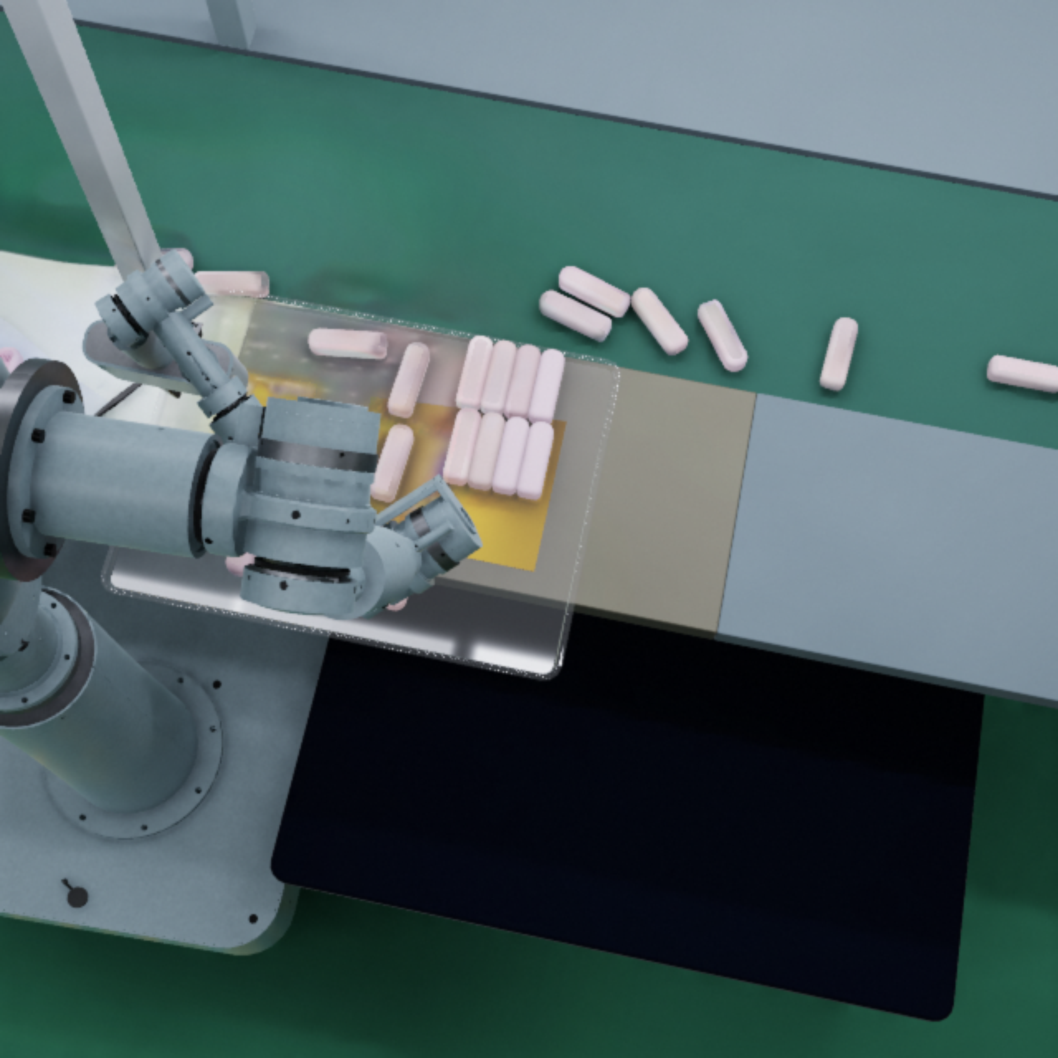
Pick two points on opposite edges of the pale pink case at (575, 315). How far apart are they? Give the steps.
Actual size: about 9.7 cm
Endpoints: (540, 298), (608, 332)
Size in pixels = sqrt((608 - 540)^2 + (332 - 298)^2) = 76 px
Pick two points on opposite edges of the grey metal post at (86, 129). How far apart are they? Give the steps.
Actual size: about 5.7 cm
Endpoints: (61, 141), (110, 120)
Size in pixels = sqrt((110 - 61)^2 + (141 - 120)^2) = 53 px
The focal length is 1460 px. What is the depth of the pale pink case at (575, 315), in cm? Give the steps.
Distance = focal length * actual size / size in pixels = 1460 * 9.7 / 76 = 186.3 cm
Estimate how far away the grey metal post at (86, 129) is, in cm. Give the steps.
Distance = focal length * actual size / size in pixels = 1460 * 5.7 / 53 = 157.0 cm
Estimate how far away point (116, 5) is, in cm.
201.2
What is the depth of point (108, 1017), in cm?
225.9
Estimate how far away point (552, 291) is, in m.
1.853
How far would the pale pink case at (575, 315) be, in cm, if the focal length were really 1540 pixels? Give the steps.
Distance = focal length * actual size / size in pixels = 1540 * 9.7 / 76 = 196.6 cm
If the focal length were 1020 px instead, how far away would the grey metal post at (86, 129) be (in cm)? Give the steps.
Distance = focal length * actual size / size in pixels = 1020 * 5.7 / 53 = 109.7 cm
